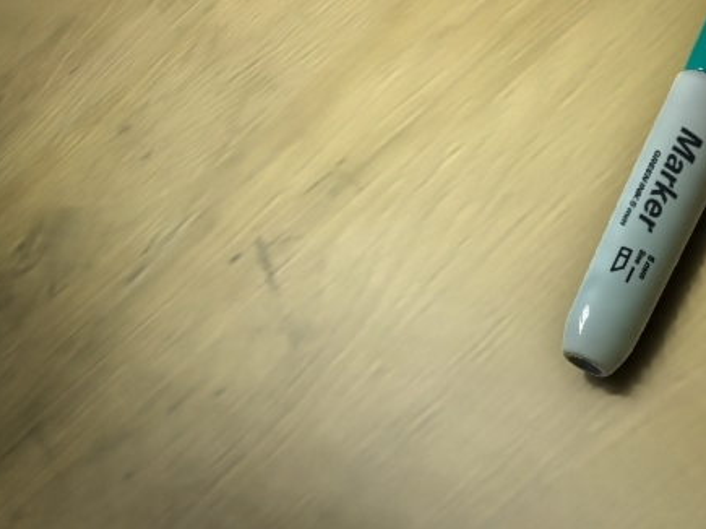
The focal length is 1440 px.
Say which is more distant from the camera: the surface at x=682, y=213 or the surface at x=77, y=339.
The surface at x=77, y=339.

Checking: how far is the surface at x=47, y=215 from my camera right now (centimetres)?
48.5 cm.

Say the depth of the surface at x=442, y=276. Use centimetres.
40.8 cm.

